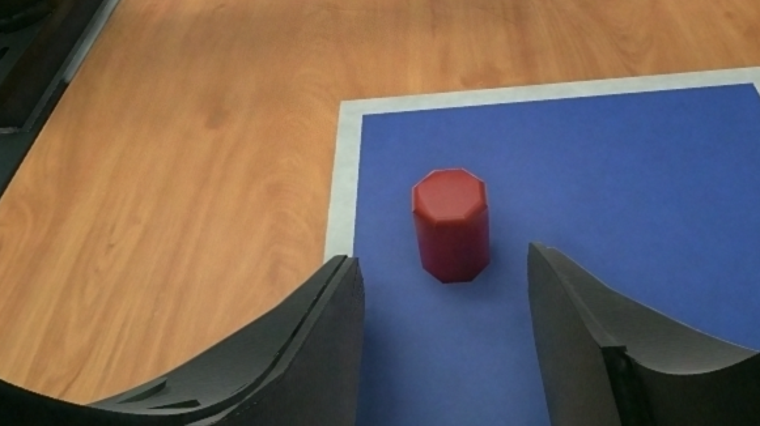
**Question:** Quick sanity check: is the surface at column 41, row 301 closer than 10cm to the end effector tips?
[A] Yes
[B] No
**Answer:** B

**Question:** What's the distance between the gripper's fingertips and the surface at column 67, row 137?
[A] 19cm
[B] 34cm
[C] 60cm
**Answer:** B

